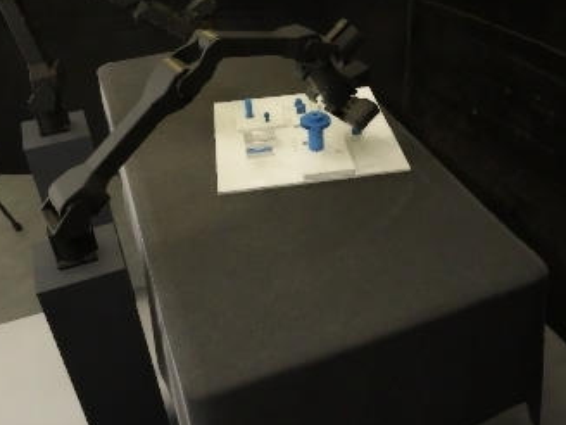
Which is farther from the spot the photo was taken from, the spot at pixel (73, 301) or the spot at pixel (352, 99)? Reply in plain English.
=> Seen from the camera, of the spot at pixel (73, 301) and the spot at pixel (352, 99) the further one is the spot at pixel (352, 99).
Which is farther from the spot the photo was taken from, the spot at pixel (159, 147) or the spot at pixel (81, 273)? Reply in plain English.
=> Seen from the camera, of the spot at pixel (159, 147) and the spot at pixel (81, 273) the further one is the spot at pixel (159, 147).
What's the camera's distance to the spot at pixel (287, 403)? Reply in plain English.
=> The z-distance from the camera to the spot at pixel (287, 403) is 0.955 m.
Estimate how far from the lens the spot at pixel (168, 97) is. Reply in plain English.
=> From the lens, the spot at pixel (168, 97) is about 1.069 m away.
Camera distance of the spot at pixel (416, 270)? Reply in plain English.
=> Along the camera's viewing axis, the spot at pixel (416, 270) is 1.052 m out.
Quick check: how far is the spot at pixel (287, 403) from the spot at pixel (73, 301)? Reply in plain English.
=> A straight line from the spot at pixel (287, 403) to the spot at pixel (73, 301) would be 0.413 m long.
